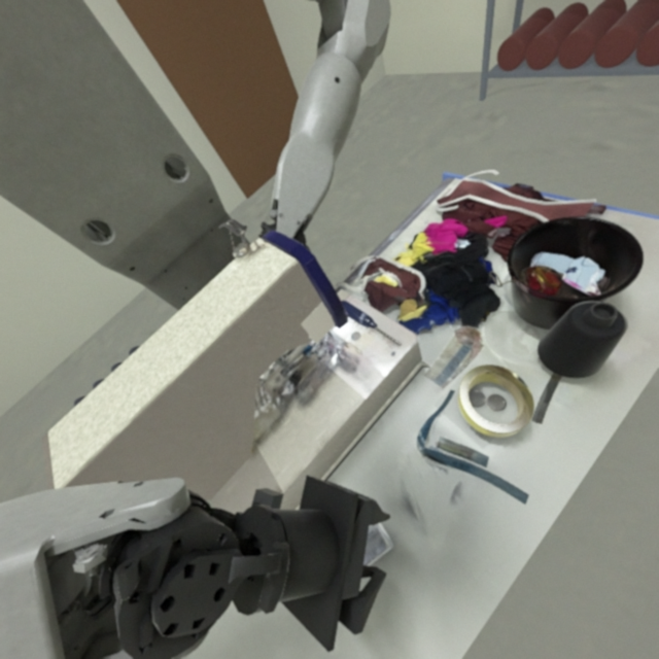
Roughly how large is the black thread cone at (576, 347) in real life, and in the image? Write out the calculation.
Real size ~ 12.8 cm
Edges: (553, 372), (615, 307)
Apparent size = sqrt((615 - 553)**2 + (372 - 307)**2) = 90 px
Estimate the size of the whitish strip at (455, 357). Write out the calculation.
Real size ~ 12.6 cm
Edges: (437, 384), (475, 329)
Apparent size = sqrt((475 - 437)**2 + (384 - 329)**2) = 67 px
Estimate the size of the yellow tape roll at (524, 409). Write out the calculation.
Real size ~ 10.0 cm
Edges: (470, 425), (518, 376)
Apparent size = sqrt((518 - 470)**2 + (425 - 376)**2) = 69 px
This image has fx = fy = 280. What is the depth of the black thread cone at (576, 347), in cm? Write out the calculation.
Distance = focal length * real size / apparent size = 280 * 12.8 / 90 = 39.8 cm
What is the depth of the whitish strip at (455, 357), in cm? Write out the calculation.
Distance = focal length * real size / apparent size = 280 * 12.6 / 67 = 52.7 cm
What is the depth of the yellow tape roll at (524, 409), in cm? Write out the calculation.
Distance = focal length * real size / apparent size = 280 * 10.0 / 69 = 40.6 cm
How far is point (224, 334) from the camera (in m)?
0.289
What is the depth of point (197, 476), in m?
0.376
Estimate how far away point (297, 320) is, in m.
0.352
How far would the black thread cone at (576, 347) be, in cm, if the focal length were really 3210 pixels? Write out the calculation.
Distance = focal length * real size / apparent size = 3210 * 12.8 / 90 = 456.5 cm
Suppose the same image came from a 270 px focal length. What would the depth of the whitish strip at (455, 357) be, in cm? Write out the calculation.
Distance = focal length * real size / apparent size = 270 * 12.6 / 67 = 50.8 cm
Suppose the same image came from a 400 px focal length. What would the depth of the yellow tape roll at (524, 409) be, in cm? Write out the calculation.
Distance = focal length * real size / apparent size = 400 * 10.0 / 69 = 58.0 cm
